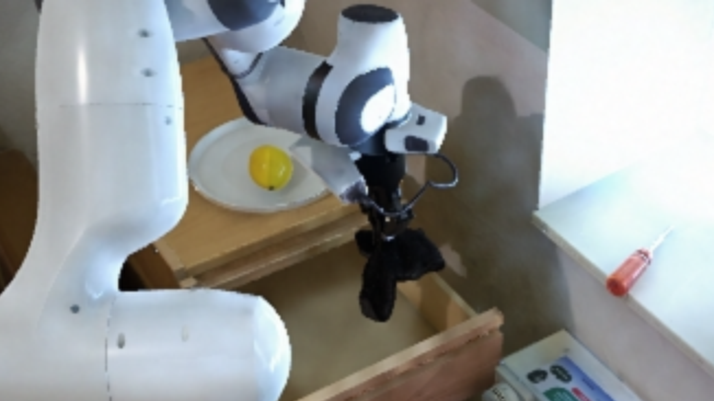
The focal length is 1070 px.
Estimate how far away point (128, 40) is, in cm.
77.6
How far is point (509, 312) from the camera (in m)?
1.771
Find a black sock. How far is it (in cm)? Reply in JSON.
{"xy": [379, 266], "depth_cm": 151.2}
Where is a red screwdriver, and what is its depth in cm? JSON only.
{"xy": [625, 277], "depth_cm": 139.9}
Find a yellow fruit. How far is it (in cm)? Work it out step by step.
Location: (277, 165)
Edge pixels: (253, 151), (285, 183)
Size in pixels = sqrt((285 - 253)^2 + (183 - 151)^2) = 45 px
Actual size: about 7.1 cm
Distance from the camera = focal length * actual size / size in pixels = 1070 * 7.1 / 45 = 168.8 cm
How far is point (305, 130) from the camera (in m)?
1.252
